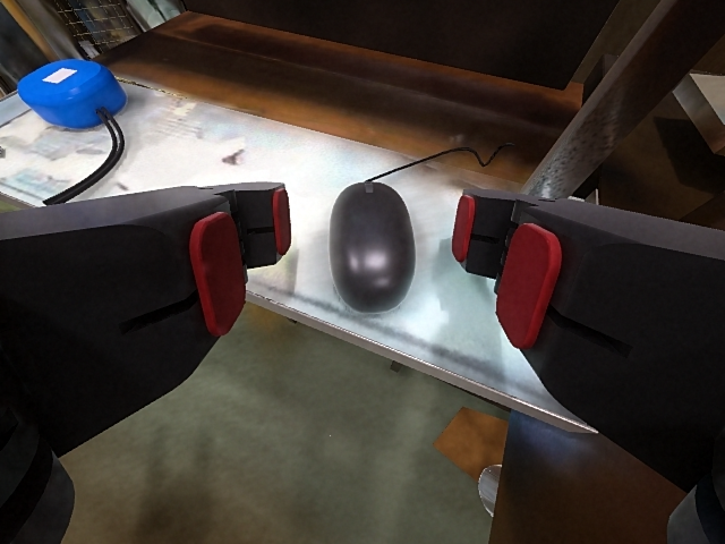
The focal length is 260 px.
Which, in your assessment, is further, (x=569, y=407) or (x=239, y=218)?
(x=239, y=218)

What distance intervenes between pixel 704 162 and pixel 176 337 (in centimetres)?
49.2

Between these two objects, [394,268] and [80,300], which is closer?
[80,300]

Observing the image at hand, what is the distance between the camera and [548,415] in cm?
13.8

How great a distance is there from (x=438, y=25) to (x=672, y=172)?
0.982 feet

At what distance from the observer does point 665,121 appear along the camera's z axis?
32.3 centimetres

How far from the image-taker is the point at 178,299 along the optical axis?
0.061 m

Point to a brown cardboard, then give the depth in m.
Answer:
(476, 435), 0.959 m

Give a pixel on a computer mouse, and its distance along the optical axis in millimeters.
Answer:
(376, 211), 169 millimeters

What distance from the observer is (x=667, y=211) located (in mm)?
253

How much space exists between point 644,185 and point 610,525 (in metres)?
0.302

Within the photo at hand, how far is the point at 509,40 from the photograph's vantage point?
0.936ft

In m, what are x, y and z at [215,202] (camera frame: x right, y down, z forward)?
(-0.045, -0.021, 0.080)

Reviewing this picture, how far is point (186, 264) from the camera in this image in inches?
2.45

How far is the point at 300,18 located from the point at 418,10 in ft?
0.537

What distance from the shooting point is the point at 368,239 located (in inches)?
6.14

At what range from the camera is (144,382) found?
0.193 ft

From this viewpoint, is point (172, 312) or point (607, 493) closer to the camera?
point (172, 312)

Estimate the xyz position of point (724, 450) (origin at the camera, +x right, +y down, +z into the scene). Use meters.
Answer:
(0.052, 0.025, 0.037)
